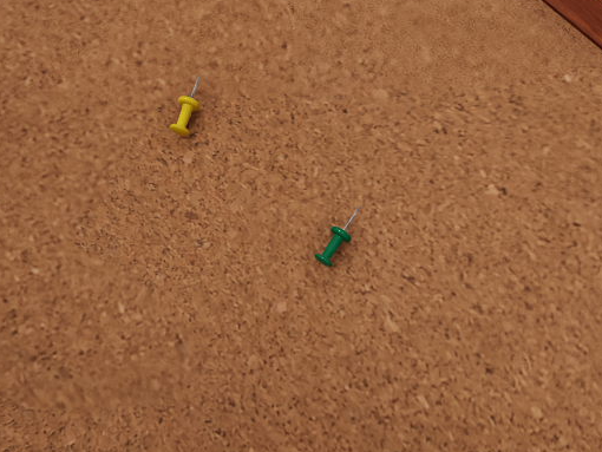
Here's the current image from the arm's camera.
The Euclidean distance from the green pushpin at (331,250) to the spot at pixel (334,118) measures 5.3 cm.
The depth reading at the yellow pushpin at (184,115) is 18.9 cm.
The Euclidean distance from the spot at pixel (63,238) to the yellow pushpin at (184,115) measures 5.9 cm.
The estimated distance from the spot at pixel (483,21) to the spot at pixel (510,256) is 9.8 cm.
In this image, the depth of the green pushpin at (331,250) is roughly 17.4 cm.
